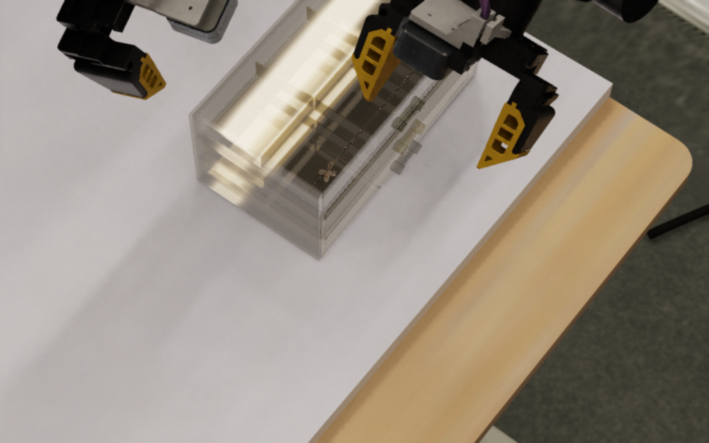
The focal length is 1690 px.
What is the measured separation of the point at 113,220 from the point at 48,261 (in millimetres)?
65

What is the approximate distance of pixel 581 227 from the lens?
4.764 feet

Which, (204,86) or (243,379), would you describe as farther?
(204,86)

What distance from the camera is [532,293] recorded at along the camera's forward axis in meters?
1.420

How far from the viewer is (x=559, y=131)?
58.10 inches

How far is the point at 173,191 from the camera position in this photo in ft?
4.731

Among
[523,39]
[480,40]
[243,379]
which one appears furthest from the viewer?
[243,379]

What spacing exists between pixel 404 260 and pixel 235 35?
27.3cm

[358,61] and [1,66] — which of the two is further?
[1,66]

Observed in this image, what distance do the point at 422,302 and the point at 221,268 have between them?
6.69 inches

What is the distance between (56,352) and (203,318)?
121 mm

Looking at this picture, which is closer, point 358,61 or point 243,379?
point 358,61

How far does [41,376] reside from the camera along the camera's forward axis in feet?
4.449

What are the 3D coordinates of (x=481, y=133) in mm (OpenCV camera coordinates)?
(111, -76, 1474)

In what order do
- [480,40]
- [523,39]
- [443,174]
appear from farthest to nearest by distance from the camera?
[443,174], [523,39], [480,40]

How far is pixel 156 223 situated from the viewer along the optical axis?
1.427m

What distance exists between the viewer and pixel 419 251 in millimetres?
1417

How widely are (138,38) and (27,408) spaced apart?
366mm

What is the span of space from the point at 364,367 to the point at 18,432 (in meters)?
0.279

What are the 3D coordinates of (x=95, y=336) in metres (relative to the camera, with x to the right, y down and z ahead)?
(-0.210, 0.093, 1.374)

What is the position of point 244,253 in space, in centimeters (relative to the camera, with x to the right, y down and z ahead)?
(-9.2, 2.7, 141.3)

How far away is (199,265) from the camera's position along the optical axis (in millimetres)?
1407

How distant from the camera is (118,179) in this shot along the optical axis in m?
1.447
